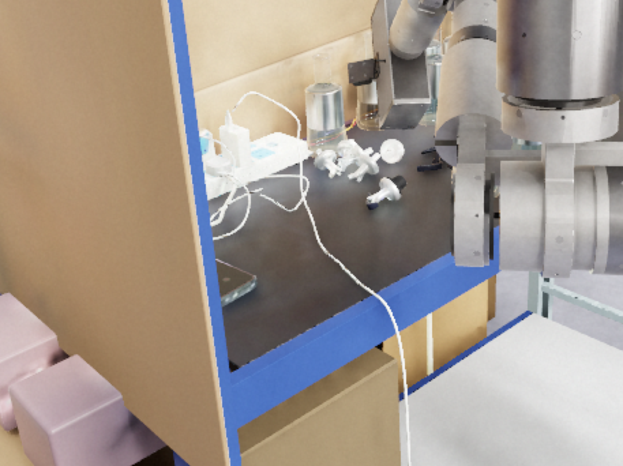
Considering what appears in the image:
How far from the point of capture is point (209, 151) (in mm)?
1186

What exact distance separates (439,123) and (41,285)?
481mm

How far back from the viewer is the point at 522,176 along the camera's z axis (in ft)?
1.91

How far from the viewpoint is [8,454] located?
0.89 metres

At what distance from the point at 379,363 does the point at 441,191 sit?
0.27 metres

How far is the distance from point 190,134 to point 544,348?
1.40 metres

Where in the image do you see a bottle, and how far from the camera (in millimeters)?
(318, 104), 1238 millimeters

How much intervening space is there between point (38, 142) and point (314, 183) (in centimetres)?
50.5

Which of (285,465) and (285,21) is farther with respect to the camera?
(285,21)

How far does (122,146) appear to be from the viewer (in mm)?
634

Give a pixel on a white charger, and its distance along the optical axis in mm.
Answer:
[236, 138], 1162 mm

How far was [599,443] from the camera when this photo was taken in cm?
160.5

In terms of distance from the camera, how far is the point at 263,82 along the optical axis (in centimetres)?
126.7

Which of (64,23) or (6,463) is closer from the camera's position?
(64,23)

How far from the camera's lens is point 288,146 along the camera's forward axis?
1.24 meters

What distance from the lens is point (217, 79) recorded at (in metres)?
1.21

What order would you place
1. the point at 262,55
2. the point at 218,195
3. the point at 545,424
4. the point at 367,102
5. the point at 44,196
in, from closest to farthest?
the point at 44,196, the point at 218,195, the point at 262,55, the point at 367,102, the point at 545,424

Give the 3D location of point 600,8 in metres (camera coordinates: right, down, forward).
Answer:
(0.174, -0.136, 0.515)

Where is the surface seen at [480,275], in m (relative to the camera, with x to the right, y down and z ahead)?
(0.199, 0.050, 1.018)
